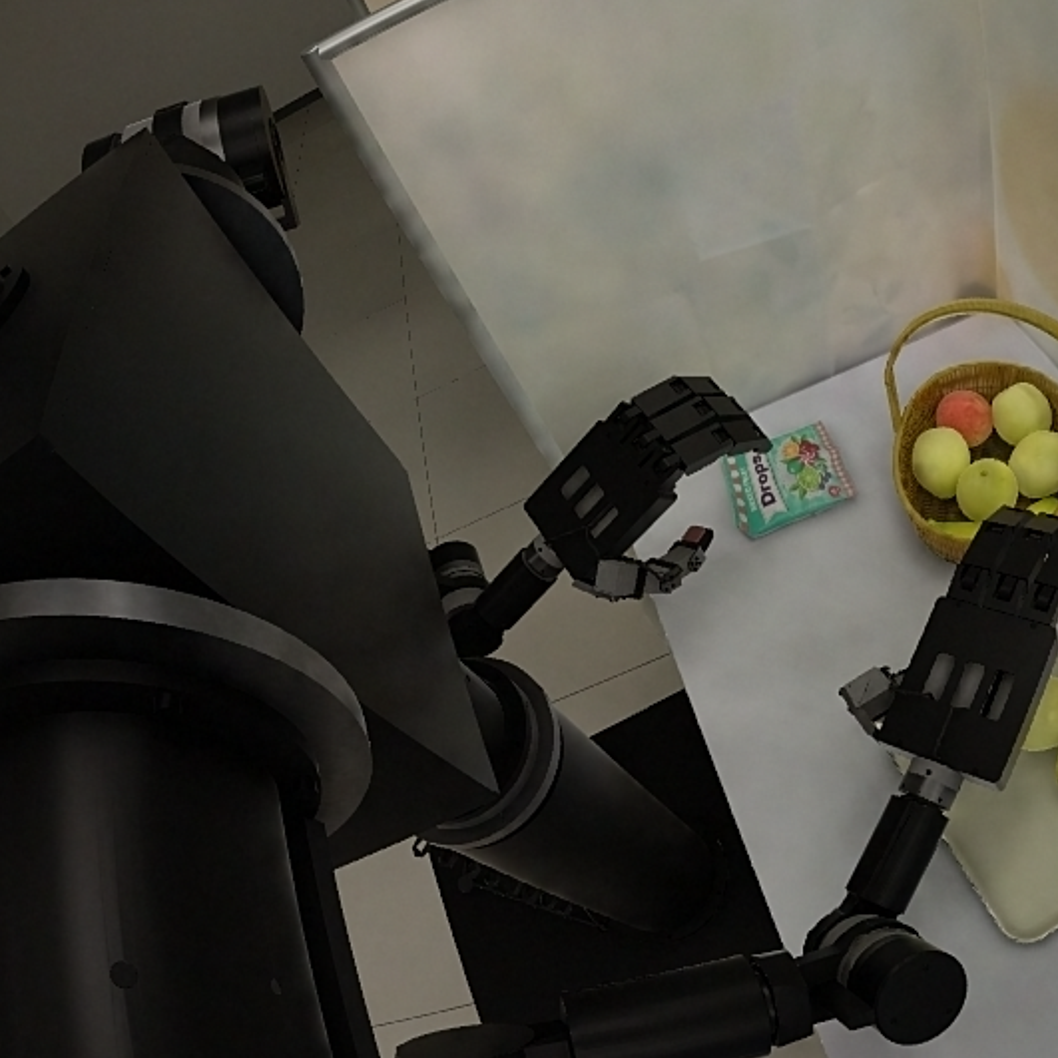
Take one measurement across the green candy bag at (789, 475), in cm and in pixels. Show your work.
Real size ~ 15.0 cm
Endpoints: (731, 499), (840, 455)
Size in the image = sqrt((840 - 731)**2 + (499 - 455)**2) = 118 px
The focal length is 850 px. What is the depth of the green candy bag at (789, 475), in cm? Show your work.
Distance = focal length * real size / size in the image = 850 * 15.0 / 118 = 108.1 cm
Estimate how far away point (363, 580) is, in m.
0.441
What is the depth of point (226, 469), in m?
0.340
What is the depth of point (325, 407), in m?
0.528
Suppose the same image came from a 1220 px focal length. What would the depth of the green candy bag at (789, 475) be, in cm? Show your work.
Distance = focal length * real size / size in the image = 1220 * 15.0 / 118 = 155.1 cm
